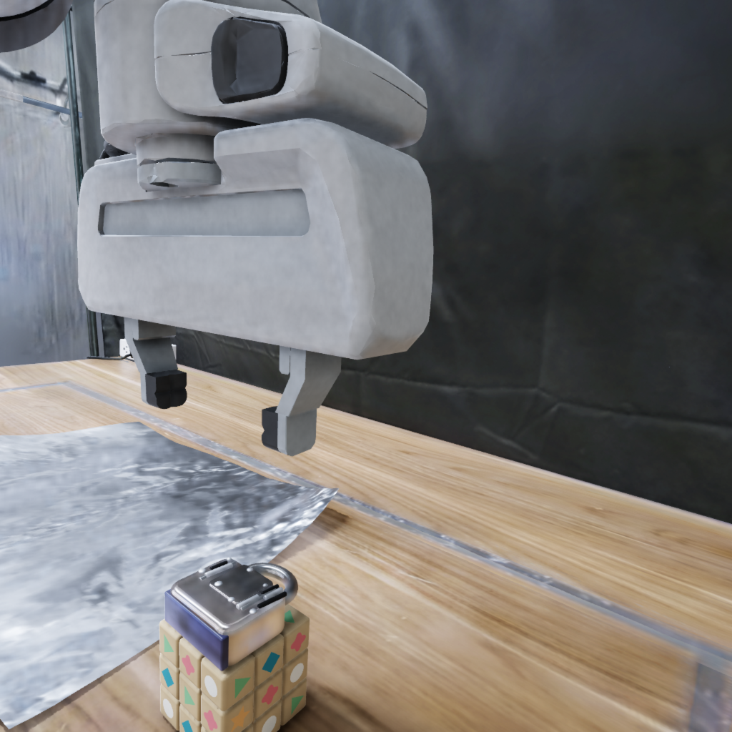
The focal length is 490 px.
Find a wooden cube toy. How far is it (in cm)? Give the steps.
Location: (205, 695)
Endpoints: (160, 668), (307, 668)
Size in the image = 307 − 160 = 147 px
Physical size ≈ 7.6 cm
Distance from the camera = focal length × physical size ÷ size in the image = 490 × 7.6 ÷ 147 = 25.3 cm
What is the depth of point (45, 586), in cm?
36.0
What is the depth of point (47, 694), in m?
0.270
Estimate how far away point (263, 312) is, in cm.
17.9
